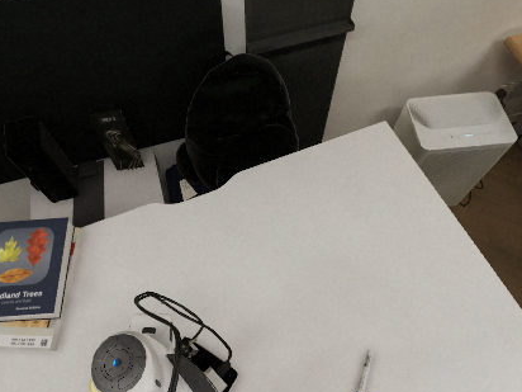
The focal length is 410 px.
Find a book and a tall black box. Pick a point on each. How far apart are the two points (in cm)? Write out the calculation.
Book: pixel (33, 263), depth ≈ 96.4 cm
Tall black box: pixel (43, 159), depth ≈ 112.9 cm
Difference across the image ≈ 26.5 cm
Depth difference = 112.9 - 96.4 = 16.5 cm
Total distance = √(difference across the image² + depth difference²) = √(26.5² + 16.5²) = 31.2 cm
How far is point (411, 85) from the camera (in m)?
1.58
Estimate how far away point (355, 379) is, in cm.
88.6
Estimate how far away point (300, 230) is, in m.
1.06
